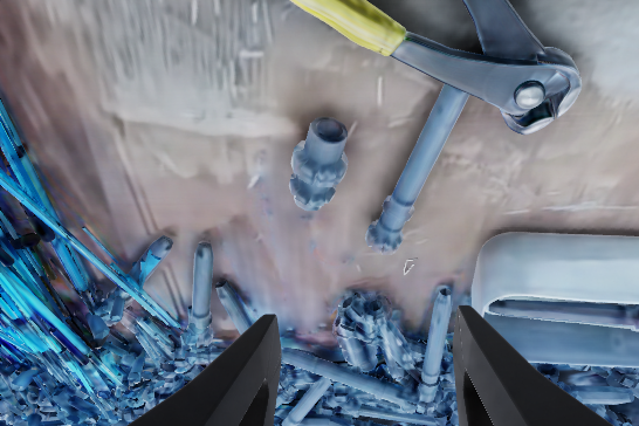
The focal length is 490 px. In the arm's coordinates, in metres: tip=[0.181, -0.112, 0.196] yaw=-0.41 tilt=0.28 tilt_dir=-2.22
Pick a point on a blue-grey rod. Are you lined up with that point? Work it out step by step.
Blue-grey rod: pixel (398, 201)
Going straight down, the gripper lands at: (391, 82)
Gap right in the picture ~ 0.006 m
Gap up in the picture ~ -0.051 m
Picture right, in the arm's axes = (cos(yaw), sin(yaw)) = (cos(-0.41), sin(-0.41)) = (0.917, -0.399)
Picture up, in the arm's axes = (-sin(yaw), cos(yaw)) = (0.399, 0.917)
Move = gap right * picture right + gap up * picture up = 0.006 * (0.917, -0.399) + (-0.051) * (0.399, 0.917) = (-0.015, -0.049) m
Goal = tip + move = (0.181, -0.112) + (-0.015, -0.049) = (0.166, -0.161) m
Distance to move = sqrt((-0.015)**2 + (-0.049)**2) = 0.051 m
Lined up (within 0.02 m)? 0.051 >= 0.02, so no
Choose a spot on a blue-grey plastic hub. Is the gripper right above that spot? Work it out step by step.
Blue-grey plastic hub: pixel (324, 165)
Going straight down, the gripper lands at: (391, 82)
Gap right in the picture ~ -0.025 m
Gap up in the picture ~ -0.026 m
Picture right, in the arm's axes = (cos(yaw), sin(yaw)) = (cos(-0.41), sin(-0.41)) = (0.917, -0.399)
Picture up, in the arm's axes = (-sin(yaw), cos(yaw)) = (0.399, 0.917)
Move = gap right * picture right + gap up * picture up = -0.025 * (0.917, -0.399) + (-0.026) * (0.399, 0.917) = (-0.033, -0.014) m
Goal = tip + move = (0.181, -0.112) + (-0.033, -0.014) = (0.148, -0.126) m
Distance to move = sqrt((-0.033)**2 + (-0.014)**2) = 0.036 m
Lined up (within 0.02 m)? 0.036 >= 0.02, so no
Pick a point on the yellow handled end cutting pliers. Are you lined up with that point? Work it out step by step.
Yellow handled end cutting pliers: pixel (528, 76)
Going straight down, the gripper lands at: (391, 82)
Gap right in the picture ~ 0.046 m
Gap up in the picture ~ 0.014 m
Picture right, in the arm's axes = (cos(yaw), sin(yaw)) = (cos(-0.41), sin(-0.41)) = (0.917, -0.399)
Picture up, in the arm's axes = (-sin(yaw), cos(yaw)) = (0.399, 0.917)
Move = gap right * picture right + gap up * picture up = 0.046 * (0.917, -0.399) + 0.014 * (0.399, 0.917) = (0.048, -0.006) m
Goal = tip + move = (0.181, -0.112) + (0.048, -0.006) = (0.229, -0.118) m
Distance to move = sqrt(0.048**2 + (-0.006)**2) = 0.048 m
Lined up (within 0.02 m)? 0.048 >= 0.02, so no
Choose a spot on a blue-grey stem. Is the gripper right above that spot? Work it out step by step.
Blue-grey stem: pixel (630, 316)
Going straight down, the gripper lands at: (391, 82)
Gap right in the picture ~ 0.127 m
Gap up in the picture ~ -0.111 m
Picture right, in the arm's axes = (cos(yaw), sin(yaw)) = (cos(-0.41), sin(-0.41)) = (0.917, -0.399)
Picture up, in the arm's axes = (-sin(yaw), cos(yaw)) = (0.399, 0.917)
Move = gap right * picture right + gap up * picture up = 0.127 * (0.917, -0.399) + (-0.111) * (0.399, 0.917) = (0.072, -0.152) m
Goal = tip + move = (0.181, -0.112) + (0.072, -0.152) = (0.253, -0.264) m
Distance to move = sqrt(0.072**2 + (-0.152)**2) = 0.168 m
Lined up (within 0.02 m)? 0.168 >= 0.02, so no
